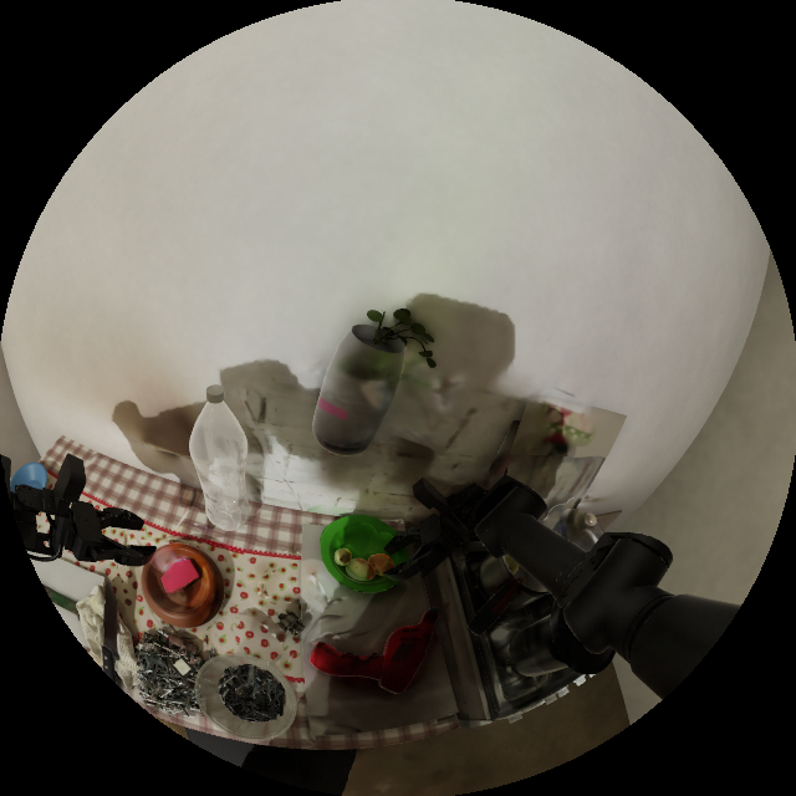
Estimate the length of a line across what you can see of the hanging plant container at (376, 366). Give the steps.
Actual size: about 23.2 cm
Opposite edges: (316, 439), (413, 323)
Size in pixels = sqrt((413 - 316)^2 + (439 - 323)^2) = 151 px
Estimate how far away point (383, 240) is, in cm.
34.4
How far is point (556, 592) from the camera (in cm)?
24.6
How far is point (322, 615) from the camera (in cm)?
42.3
